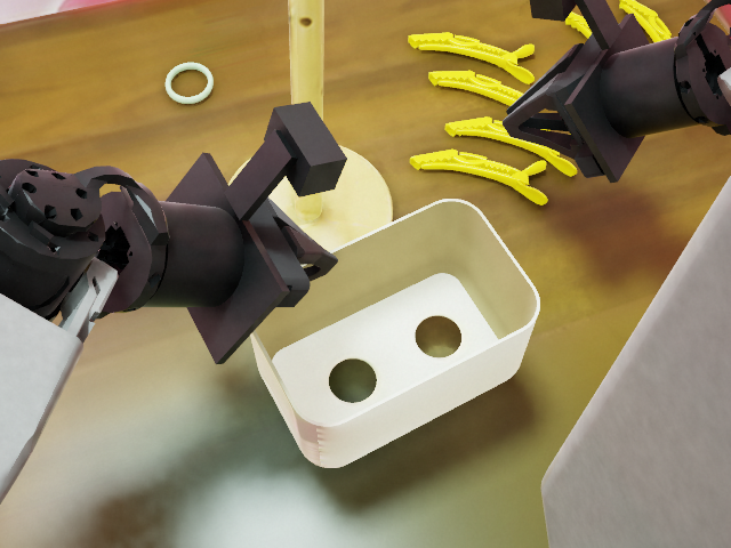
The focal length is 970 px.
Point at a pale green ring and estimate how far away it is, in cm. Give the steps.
Pixel: (199, 96)
Edges: (165, 83), (213, 83)
Span in pixels = 213 - 165 = 48 px
True span ≈ 4.0 cm
Depth = focal length · true span / span in pixels = 970 · 4.0 / 48 = 80.8 cm
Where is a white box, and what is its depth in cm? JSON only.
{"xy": [451, 260], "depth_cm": 70.4}
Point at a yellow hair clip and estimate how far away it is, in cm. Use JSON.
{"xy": [483, 168], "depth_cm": 80.1}
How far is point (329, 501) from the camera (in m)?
0.659
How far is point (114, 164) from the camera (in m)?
0.792
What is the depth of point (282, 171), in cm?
49.7
